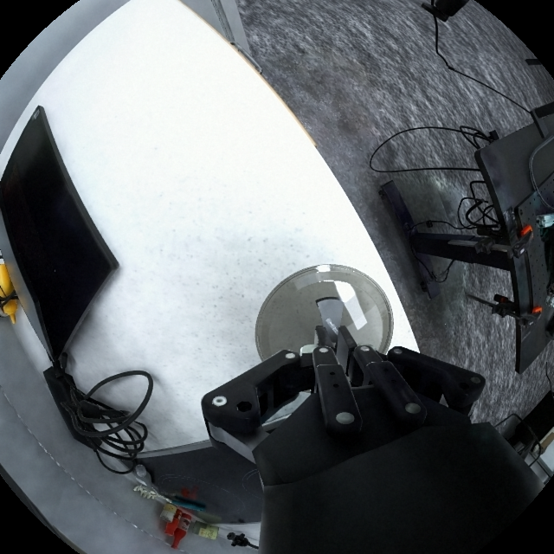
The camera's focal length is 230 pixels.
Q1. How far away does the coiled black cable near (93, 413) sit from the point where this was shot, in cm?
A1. 20.6

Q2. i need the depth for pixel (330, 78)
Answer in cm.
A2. 89.1

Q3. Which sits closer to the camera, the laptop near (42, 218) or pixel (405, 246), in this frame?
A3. laptop near (42, 218)

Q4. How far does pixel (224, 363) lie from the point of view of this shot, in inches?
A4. 8.9

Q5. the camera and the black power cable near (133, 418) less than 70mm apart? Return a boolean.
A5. False

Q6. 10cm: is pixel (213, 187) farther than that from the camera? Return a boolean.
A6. True

